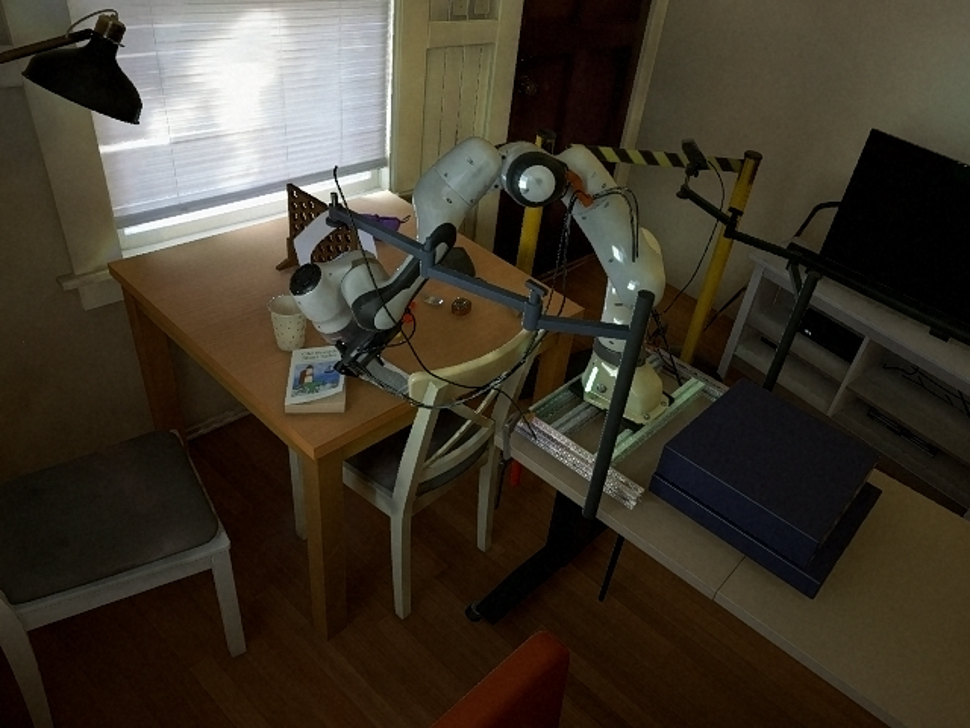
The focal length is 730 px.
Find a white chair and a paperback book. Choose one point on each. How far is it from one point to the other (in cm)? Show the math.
White chair: pixel (68, 525), depth ≈ 154.5 cm
Paperback book: pixel (302, 389), depth ≈ 160.0 cm
Offset in the image plane ≈ 55.6 cm
Depth offset = 160.0 - 154.5 = 5.5 cm
Total distance = √(offset in the image plane² + depth offset²) = √(55.6² + 5.5²) = 55.9 cm
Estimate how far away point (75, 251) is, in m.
1.844
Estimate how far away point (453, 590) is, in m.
2.151
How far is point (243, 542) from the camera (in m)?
2.154
